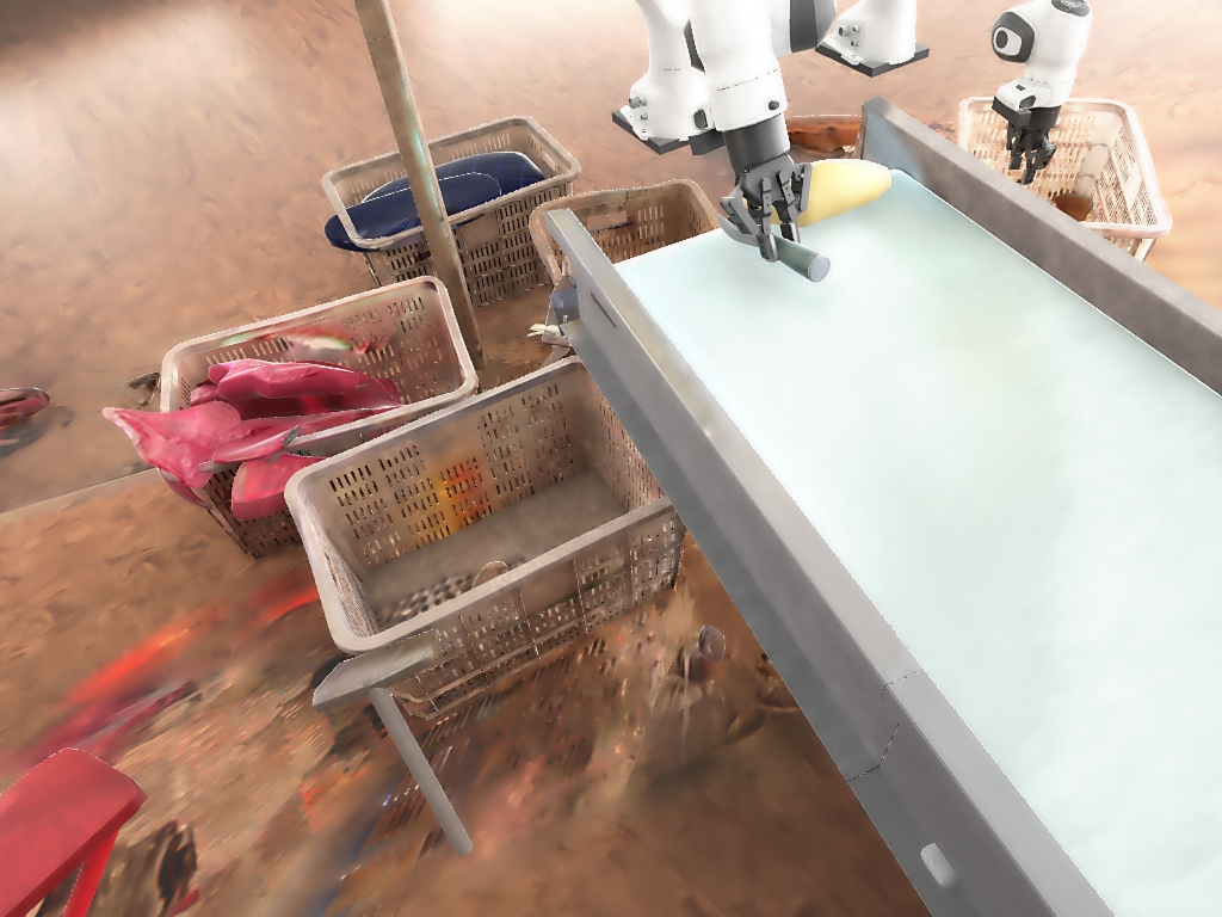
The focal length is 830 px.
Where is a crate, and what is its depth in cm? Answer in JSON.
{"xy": [599, 551], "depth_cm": 118.9}
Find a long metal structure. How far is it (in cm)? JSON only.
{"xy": [1186, 339], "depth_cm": 92.5}
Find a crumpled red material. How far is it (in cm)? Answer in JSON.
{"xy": [229, 431], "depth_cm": 136.9}
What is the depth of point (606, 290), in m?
1.054
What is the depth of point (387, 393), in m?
1.627
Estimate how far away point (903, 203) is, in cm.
121.0
